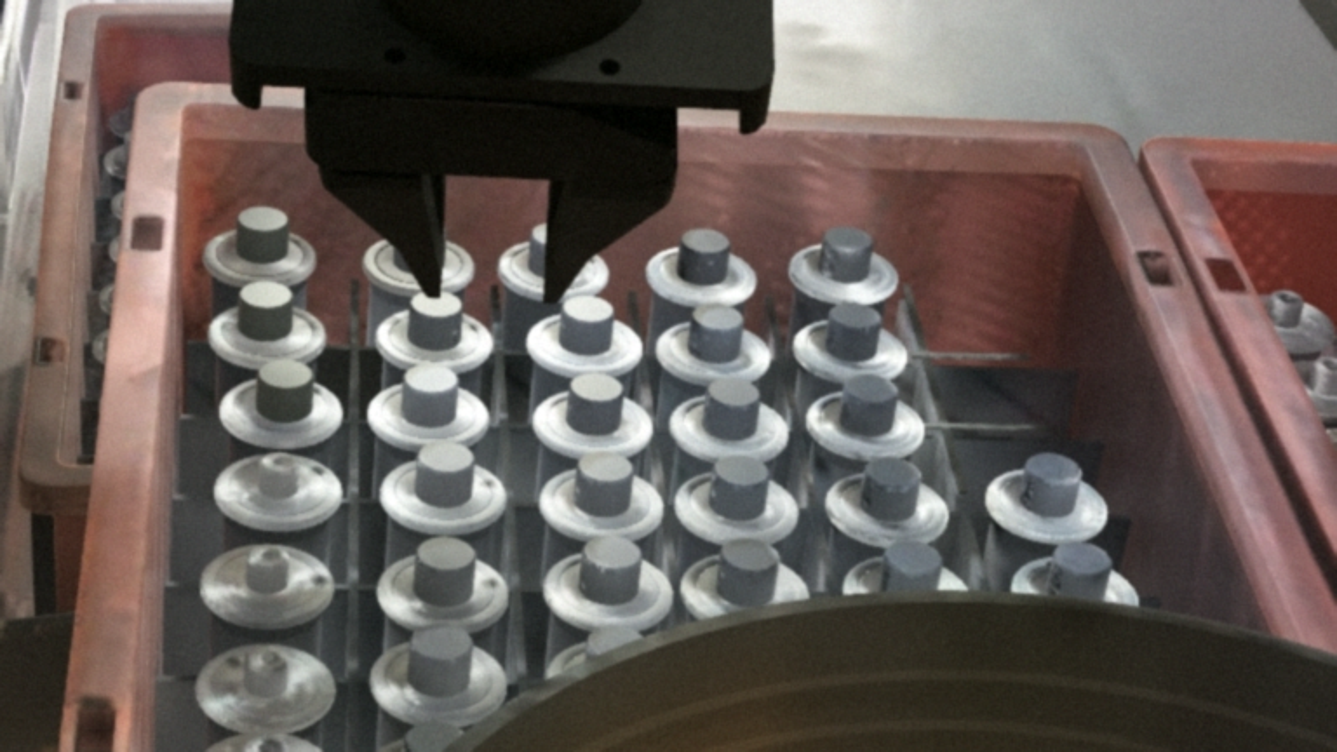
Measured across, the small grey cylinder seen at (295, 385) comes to 1.5 cm.
